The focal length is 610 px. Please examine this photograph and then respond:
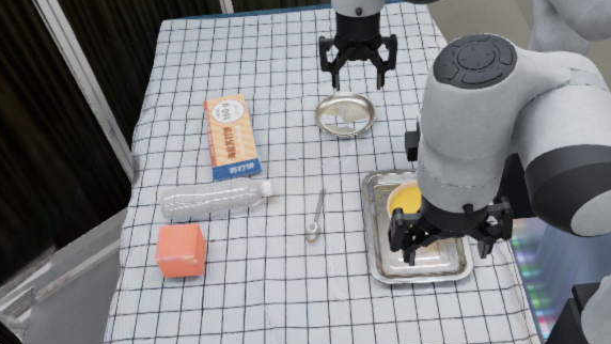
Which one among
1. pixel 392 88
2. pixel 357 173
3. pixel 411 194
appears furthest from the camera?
pixel 392 88

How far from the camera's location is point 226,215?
4.001 feet

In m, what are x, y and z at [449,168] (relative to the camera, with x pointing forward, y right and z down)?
(0.579, 0.138, -0.004)

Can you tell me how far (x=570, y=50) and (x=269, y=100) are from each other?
2.160 ft

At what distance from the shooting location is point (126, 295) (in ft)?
3.691

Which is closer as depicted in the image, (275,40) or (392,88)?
(392,88)

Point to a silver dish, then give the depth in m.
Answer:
(351, 109), 1.372 m

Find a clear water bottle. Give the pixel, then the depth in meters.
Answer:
(246, 196), 1.185 meters

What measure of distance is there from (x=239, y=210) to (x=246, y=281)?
159mm

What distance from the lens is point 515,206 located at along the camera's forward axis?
1.454 m

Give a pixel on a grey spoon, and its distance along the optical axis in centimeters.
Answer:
(315,225), 118.1 centimeters

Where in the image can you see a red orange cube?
[181,255]

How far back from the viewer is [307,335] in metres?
1.047

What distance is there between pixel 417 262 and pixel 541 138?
63.1 cm

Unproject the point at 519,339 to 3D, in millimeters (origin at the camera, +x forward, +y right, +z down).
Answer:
(1008, 358, 280)

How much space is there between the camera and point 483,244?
29.32 inches

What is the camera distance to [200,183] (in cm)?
127.6

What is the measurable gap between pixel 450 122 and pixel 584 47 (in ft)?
2.378

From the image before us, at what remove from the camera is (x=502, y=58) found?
504 millimetres

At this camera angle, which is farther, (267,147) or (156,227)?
(267,147)

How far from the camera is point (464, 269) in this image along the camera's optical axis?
42.50 inches
